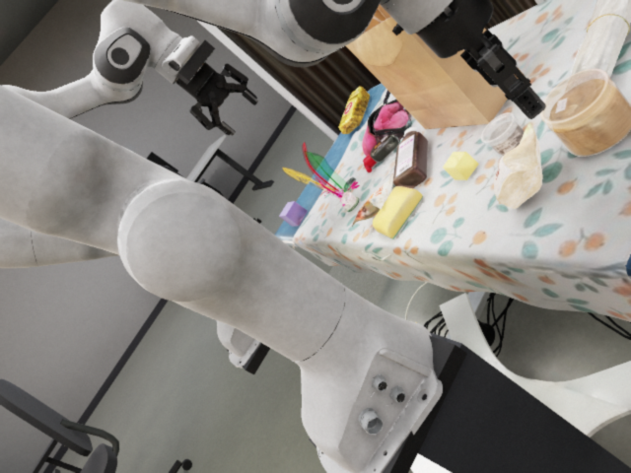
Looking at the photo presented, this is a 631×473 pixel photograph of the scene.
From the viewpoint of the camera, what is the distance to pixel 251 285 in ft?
1.40

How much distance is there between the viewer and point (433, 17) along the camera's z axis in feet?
1.50

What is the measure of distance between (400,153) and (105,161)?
2.031 feet

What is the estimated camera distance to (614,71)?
2.014 ft

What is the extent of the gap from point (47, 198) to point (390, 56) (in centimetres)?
61.3

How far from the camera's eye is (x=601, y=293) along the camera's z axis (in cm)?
49.7

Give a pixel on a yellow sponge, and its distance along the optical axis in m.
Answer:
(399, 195), 0.829 m

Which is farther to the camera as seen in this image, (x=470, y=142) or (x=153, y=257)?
(x=470, y=142)

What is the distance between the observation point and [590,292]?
511 millimetres

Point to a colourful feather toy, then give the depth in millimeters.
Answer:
[320, 166], 994 millimeters

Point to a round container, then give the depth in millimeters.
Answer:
[587,142], 543 millimeters

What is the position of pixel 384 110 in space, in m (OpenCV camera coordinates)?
(0.165, -0.303, 1.071)

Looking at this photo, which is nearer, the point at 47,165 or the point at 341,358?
the point at 47,165

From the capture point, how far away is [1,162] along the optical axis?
0.36 m

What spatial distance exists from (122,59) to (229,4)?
0.47 meters

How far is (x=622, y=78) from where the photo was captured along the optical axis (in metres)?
0.59

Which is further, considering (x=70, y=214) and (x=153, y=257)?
(x=70, y=214)

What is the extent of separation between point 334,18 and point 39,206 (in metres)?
0.31

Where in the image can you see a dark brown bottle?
(412, 146)

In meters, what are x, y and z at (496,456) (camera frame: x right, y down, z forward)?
(0.237, 0.288, 0.581)

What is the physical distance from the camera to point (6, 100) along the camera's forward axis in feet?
1.24
